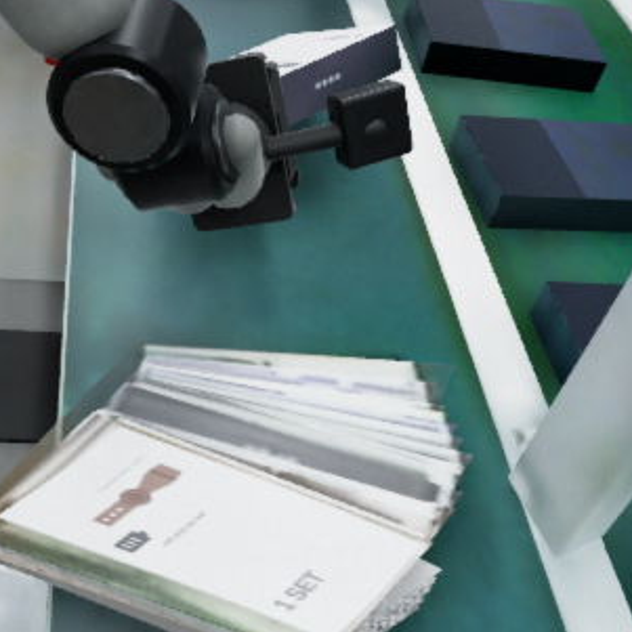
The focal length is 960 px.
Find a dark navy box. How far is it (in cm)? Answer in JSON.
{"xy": [477, 24], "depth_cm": 91.3}
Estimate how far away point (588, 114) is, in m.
0.887
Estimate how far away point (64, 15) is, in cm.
38.5
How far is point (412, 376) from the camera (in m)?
0.610
